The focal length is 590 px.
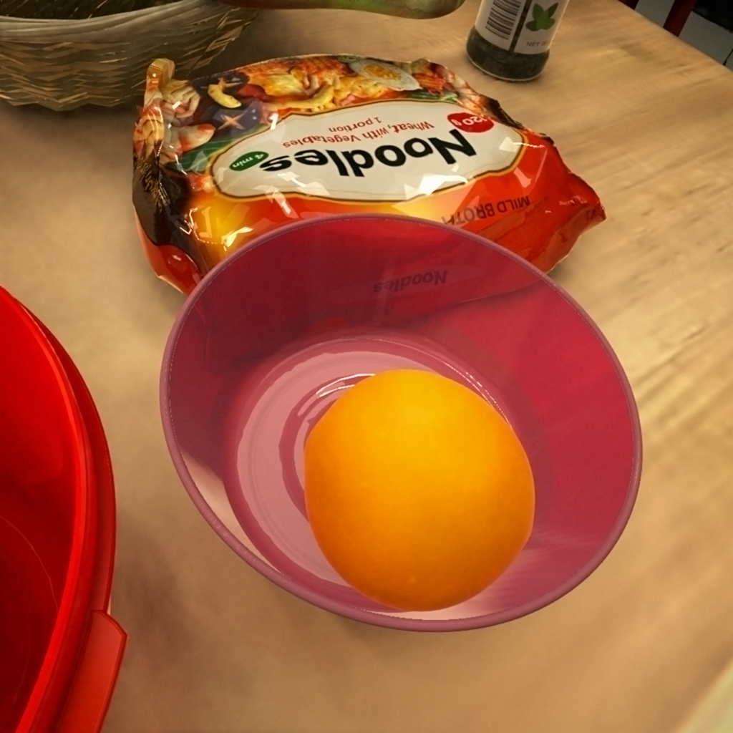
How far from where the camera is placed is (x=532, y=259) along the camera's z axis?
0.224 metres

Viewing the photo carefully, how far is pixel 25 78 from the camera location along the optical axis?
223mm

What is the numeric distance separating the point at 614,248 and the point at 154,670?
24.2 cm

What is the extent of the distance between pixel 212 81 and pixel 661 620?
237 mm

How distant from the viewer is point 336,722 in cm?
14.1

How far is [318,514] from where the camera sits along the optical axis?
0.425 feet

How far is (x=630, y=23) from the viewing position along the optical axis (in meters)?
0.420

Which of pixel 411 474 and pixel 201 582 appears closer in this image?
pixel 411 474

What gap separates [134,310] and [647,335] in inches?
7.73

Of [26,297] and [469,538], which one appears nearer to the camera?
[469,538]

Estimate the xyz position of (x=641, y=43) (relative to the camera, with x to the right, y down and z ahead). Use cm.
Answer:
(18.9, -22.2, 40.3)

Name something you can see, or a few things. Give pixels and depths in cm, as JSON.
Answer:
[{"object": "orange fruit", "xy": [401, 505], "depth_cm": 11.8}]

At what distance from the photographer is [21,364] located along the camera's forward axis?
0.115 m

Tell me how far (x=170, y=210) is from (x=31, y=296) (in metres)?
0.060

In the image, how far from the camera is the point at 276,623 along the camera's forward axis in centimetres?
15.1

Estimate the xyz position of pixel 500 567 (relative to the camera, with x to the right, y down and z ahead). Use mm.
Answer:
(29, 44, 129)

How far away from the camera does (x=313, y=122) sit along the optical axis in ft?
0.685

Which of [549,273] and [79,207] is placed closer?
[79,207]
